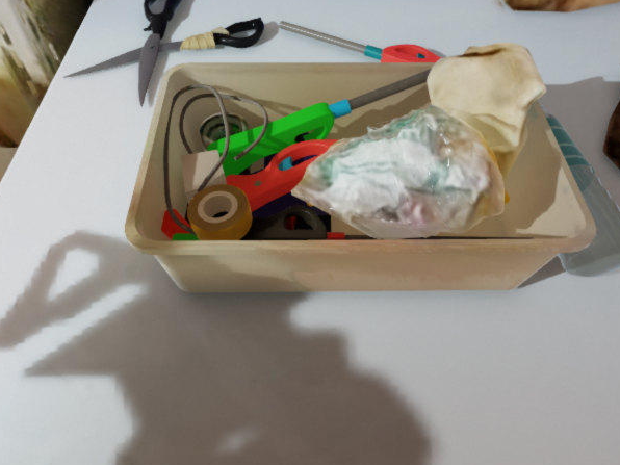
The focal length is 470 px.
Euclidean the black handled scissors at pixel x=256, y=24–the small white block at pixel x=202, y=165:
0.293 meters
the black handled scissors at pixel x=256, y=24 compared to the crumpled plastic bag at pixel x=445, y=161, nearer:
The crumpled plastic bag
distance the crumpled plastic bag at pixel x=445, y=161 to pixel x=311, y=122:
0.136 meters
